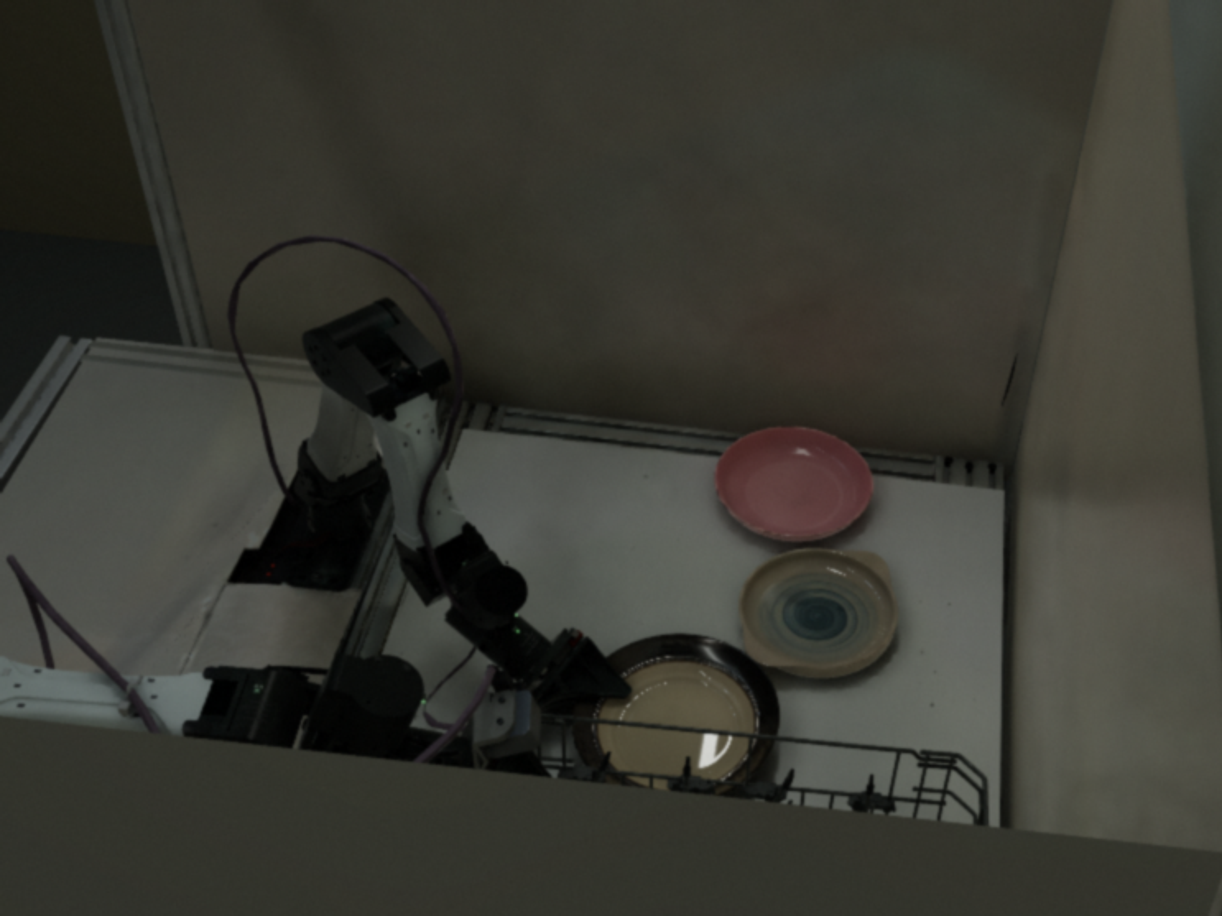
Operator: Find the true width of the beige shallow dish at (849, 607). [feet] Just the number.
Robot: 0.6
Operator: Please report the distance between the lens and the beige shallow dish at (849, 607). [feet] Just the number.
Robot: 6.4
Operator: If I drew a straight line from the beige shallow dish at (849, 607) to the grey wire dish rack at (864, 801), how long would it be? [feet] Just the number.
Robot: 1.1
Operator: camera to the grey wire dish rack distance pls
[feet] Just the number.
Robot: 5.5
